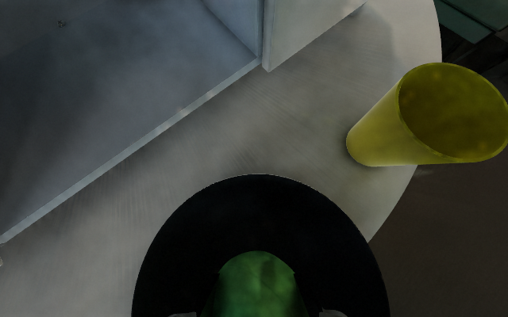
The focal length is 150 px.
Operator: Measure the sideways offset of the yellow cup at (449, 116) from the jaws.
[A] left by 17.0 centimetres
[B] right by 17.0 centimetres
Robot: B
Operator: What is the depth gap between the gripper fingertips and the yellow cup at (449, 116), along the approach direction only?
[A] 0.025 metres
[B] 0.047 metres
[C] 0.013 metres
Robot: C
